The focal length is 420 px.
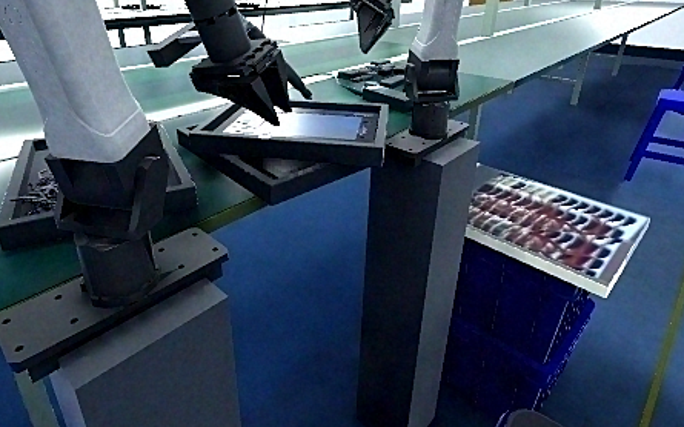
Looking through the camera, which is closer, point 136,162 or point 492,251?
point 136,162

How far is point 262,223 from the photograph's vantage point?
6.239 feet

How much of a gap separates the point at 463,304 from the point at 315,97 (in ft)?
2.06

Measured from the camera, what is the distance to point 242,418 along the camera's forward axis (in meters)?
1.14

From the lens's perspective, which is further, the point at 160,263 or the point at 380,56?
the point at 380,56

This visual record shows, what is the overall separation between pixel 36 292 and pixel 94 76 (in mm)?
244

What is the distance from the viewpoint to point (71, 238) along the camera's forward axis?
1.573 feet

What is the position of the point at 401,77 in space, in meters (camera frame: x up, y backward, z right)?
(0.381, -1.144, 0.162)

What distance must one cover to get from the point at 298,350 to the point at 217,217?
879 mm

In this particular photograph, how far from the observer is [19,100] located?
0.95 metres

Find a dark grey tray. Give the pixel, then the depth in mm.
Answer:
(205,132), 616 mm

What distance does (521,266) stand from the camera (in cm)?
94.6

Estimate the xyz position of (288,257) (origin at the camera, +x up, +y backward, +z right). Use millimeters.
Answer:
(-160, -1704, -221)

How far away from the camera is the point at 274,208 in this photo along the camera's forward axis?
6.625 feet

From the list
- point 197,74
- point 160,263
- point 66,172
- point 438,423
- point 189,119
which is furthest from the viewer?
point 438,423

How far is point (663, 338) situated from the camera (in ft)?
4.77

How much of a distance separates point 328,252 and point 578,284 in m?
1.01

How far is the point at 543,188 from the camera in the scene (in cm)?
116.4
